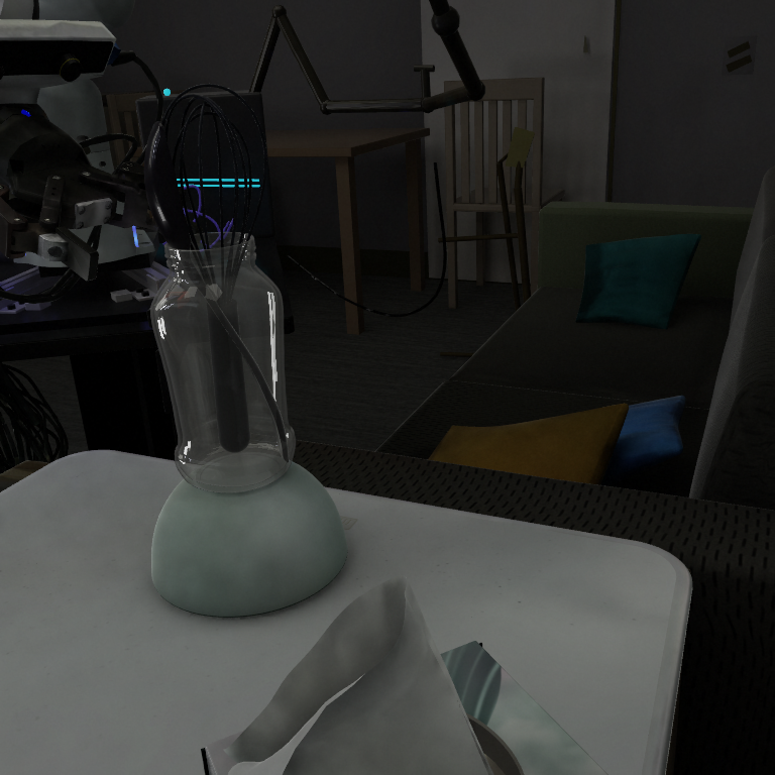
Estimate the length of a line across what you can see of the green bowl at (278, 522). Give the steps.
Physical size ≈ 14.0 cm
Edge pixels: (151, 558), (342, 526)
Apparent size = √((342 - 151)² + (558 - 526)²) = 194 px
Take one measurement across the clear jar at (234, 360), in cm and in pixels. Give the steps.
Physical size ≈ 8.2 cm
Edge pixels: (164, 369), (284, 354)
Apparent size = √((284 - 164)² + (369 - 354)²) = 121 px
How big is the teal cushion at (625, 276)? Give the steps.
Physical size ≈ 22.4 cm
Edge pixels: (584, 274), (684, 281)
Apparent size = √((684 - 584)² + (281 - 274)²) = 100 px
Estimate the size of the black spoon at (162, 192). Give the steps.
Physical size ≈ 7.2 cm
Edge pixels: (149, 134), (176, 249)
Apparent size = √((176 - 149)² + (249 - 134)²) = 118 px
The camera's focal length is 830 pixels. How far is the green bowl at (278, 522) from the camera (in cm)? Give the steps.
Depth = focal length · physical size / apparent size = 830 · 14.0 / 194 = 59.9 cm
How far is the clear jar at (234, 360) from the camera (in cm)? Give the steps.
Depth = focal length · physical size / apparent size = 830 · 8.2 / 121 = 56.2 cm
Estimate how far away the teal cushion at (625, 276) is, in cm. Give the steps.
Depth = focal length · physical size / apparent size = 830 · 22.4 / 100 = 185.9 cm
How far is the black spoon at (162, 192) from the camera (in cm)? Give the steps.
Depth = focal length · physical size / apparent size = 830 · 7.2 / 118 = 50.6 cm
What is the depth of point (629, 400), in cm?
148.3
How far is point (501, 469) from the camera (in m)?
0.997
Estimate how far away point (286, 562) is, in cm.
57.1
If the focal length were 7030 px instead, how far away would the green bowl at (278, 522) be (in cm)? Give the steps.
Depth = focal length · physical size / apparent size = 7030 · 14.0 / 194 = 507.3 cm
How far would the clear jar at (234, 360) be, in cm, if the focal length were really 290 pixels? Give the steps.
Depth = focal length · physical size / apparent size = 290 · 8.2 / 121 = 19.7 cm
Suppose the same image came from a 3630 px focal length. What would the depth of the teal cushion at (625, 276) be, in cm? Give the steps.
Depth = focal length · physical size / apparent size = 3630 · 22.4 / 100 = 813.1 cm
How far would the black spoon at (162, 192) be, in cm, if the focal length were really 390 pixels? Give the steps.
Depth = focal length · physical size / apparent size = 390 · 7.2 / 118 = 23.8 cm
